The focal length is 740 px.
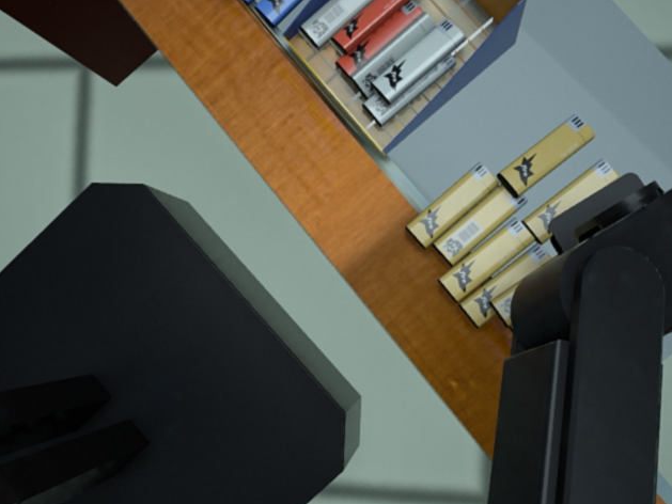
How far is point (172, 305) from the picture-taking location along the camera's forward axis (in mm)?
1159

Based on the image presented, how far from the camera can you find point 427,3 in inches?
24.43

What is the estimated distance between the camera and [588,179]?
0.58 metres

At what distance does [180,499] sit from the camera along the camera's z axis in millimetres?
1135

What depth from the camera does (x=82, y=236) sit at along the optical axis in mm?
1189

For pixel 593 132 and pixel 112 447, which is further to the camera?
pixel 112 447

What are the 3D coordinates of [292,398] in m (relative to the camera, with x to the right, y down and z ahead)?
(-0.067, 0.224, 1.120)

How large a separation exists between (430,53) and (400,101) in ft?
0.14

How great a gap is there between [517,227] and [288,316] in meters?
0.79

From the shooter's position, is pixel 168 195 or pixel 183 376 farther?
pixel 168 195

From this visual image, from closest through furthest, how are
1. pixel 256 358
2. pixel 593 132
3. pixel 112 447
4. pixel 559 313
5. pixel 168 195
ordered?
pixel 559 313 < pixel 593 132 < pixel 112 447 < pixel 256 358 < pixel 168 195

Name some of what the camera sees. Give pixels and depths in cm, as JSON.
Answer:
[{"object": "blue lighter", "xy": [275, 11], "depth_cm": 63.0}]

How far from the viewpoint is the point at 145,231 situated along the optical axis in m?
1.17

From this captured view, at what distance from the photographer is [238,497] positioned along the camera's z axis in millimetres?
1121

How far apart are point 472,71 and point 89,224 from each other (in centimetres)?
79.3

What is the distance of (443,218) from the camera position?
0.60 metres

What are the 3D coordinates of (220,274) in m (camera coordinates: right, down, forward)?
(-0.180, 0.036, 1.151)

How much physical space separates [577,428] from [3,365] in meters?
1.09
